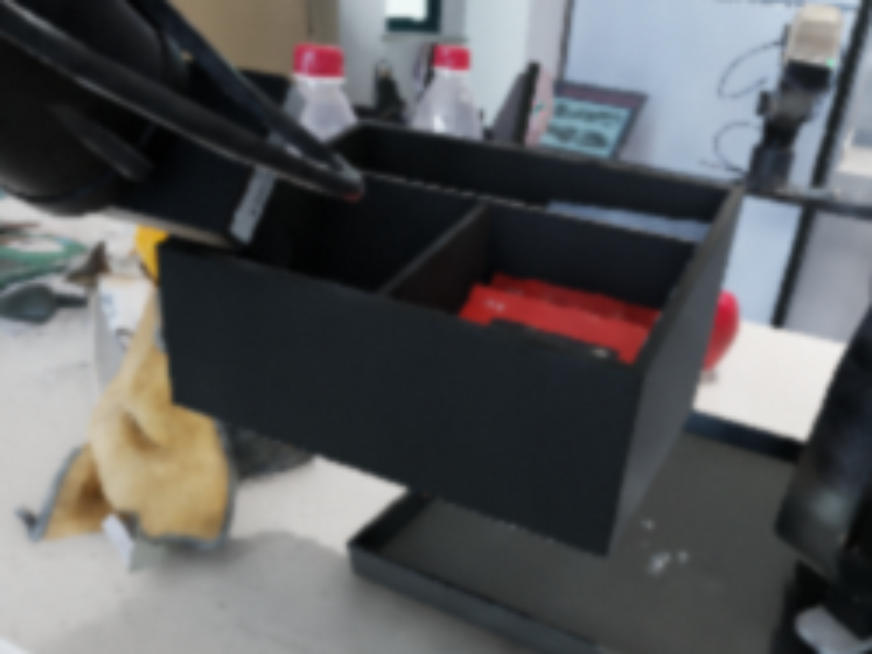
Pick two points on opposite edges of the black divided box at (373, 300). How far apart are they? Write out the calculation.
Physical size ≈ 18.0 cm
Edge pixels: (154, 247), (700, 379)
Apparent size = sqrt((700 - 154)^2 + (379 - 247)^2) = 562 px
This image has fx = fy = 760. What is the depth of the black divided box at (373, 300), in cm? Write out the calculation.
Depth = focal length * physical size / apparent size = 760 * 18.0 / 562 = 24.3 cm
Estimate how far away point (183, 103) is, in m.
0.13
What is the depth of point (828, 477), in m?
0.26
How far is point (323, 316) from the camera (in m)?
0.22
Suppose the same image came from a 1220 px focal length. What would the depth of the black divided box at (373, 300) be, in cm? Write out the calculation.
Depth = focal length * physical size / apparent size = 1220 * 18.0 / 562 = 39.1 cm
